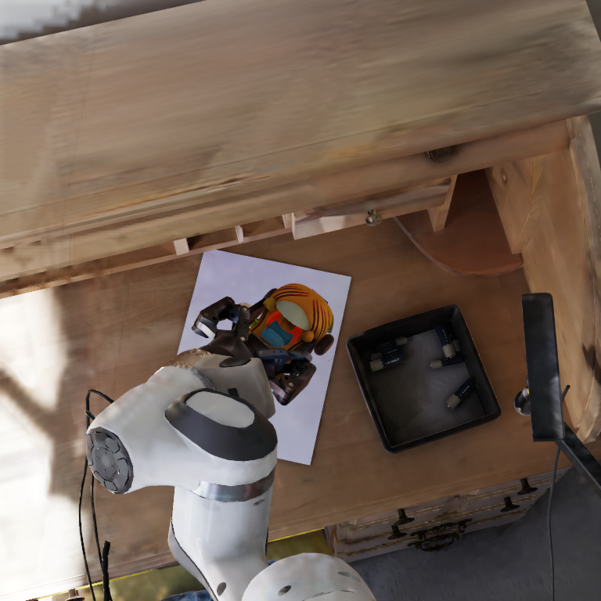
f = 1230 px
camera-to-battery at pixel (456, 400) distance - 1.7 m
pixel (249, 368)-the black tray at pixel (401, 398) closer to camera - Pixel (249, 368)
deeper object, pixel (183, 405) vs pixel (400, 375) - Pixel (400, 375)
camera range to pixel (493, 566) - 2.4 m
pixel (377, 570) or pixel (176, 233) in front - Pixel (176, 233)
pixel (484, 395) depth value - 1.7 m
